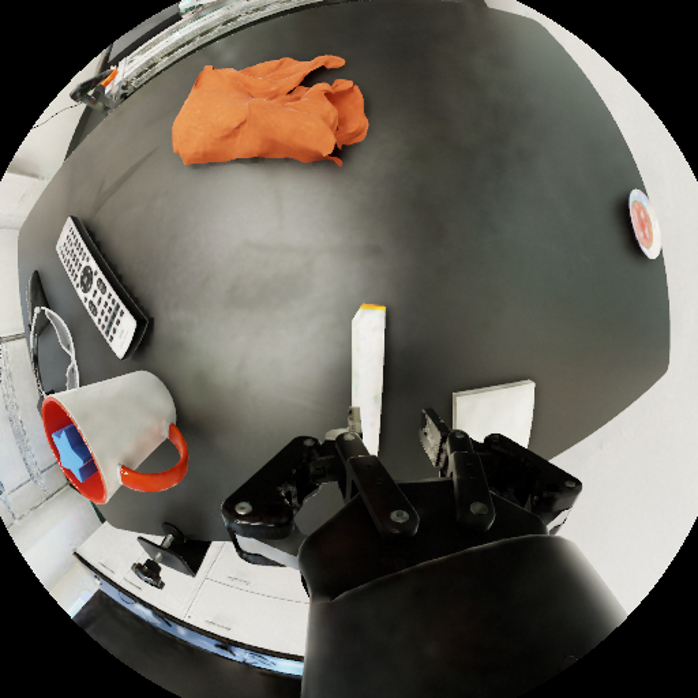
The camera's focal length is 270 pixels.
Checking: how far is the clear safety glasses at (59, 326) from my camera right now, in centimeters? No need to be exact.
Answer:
The camera is 20 centimeters from the clear safety glasses at (59, 326).
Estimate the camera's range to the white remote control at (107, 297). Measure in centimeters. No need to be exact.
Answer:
It's roughly 17 centimeters from the lens.
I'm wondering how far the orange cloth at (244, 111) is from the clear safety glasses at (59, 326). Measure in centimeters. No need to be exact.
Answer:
It comes to 34 centimeters.
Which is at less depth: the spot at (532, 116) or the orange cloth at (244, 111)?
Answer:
The orange cloth at (244, 111) is the nearer one.
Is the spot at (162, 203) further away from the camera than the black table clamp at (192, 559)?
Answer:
no
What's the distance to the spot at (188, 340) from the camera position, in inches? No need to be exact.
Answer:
8 inches.
